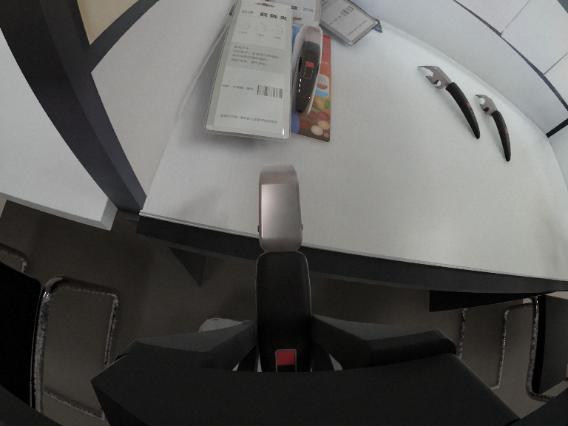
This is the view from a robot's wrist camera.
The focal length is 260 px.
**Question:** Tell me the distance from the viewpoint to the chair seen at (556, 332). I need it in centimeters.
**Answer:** 61 cm.

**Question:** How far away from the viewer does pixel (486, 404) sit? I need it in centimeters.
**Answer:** 2 cm.

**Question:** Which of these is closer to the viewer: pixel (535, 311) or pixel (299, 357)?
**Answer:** Pixel (299, 357).

